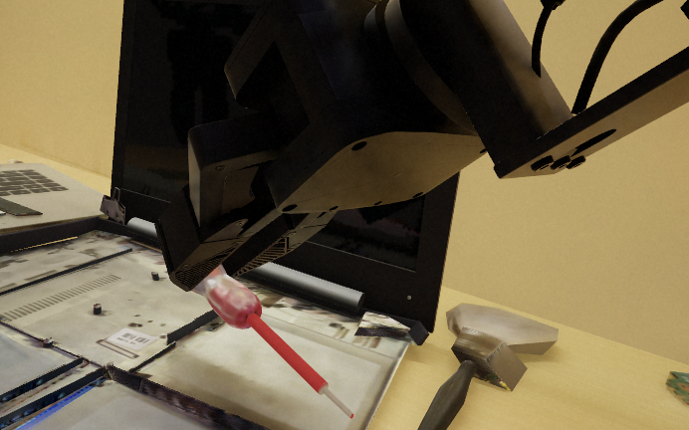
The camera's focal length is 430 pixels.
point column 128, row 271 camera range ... 0.363 metres
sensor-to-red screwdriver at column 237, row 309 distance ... 0.214 metres
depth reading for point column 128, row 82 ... 0.426 metres
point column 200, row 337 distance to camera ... 0.286 metres
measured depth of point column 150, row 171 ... 0.428 metres
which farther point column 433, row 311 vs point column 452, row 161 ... point column 433, row 311
